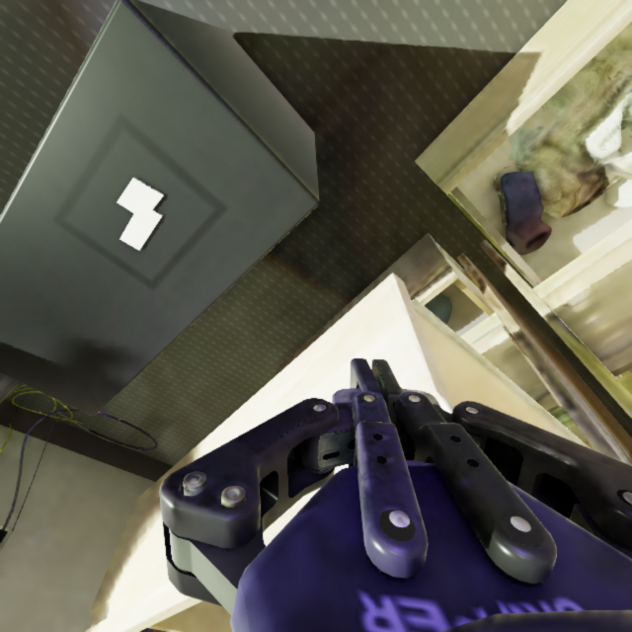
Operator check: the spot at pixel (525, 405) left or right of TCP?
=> Confirmed: right.
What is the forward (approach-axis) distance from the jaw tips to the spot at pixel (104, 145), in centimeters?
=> About 23.7 cm.
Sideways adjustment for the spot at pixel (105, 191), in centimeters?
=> Best guess: 24.5 cm to the left.
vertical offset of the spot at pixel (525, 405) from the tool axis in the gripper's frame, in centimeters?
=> The gripper's vertical error to the spot at pixel (525, 405), expressed in its own frame, is 14.5 cm down.
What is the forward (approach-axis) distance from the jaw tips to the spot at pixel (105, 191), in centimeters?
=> 25.3 cm along the approach axis.
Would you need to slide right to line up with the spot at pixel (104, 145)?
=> no
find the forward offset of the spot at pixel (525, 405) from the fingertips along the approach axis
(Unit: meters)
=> 0.211 m more.
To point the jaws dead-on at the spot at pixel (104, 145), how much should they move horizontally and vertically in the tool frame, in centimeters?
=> You'd move 23.1 cm to the left and 14.1 cm up.
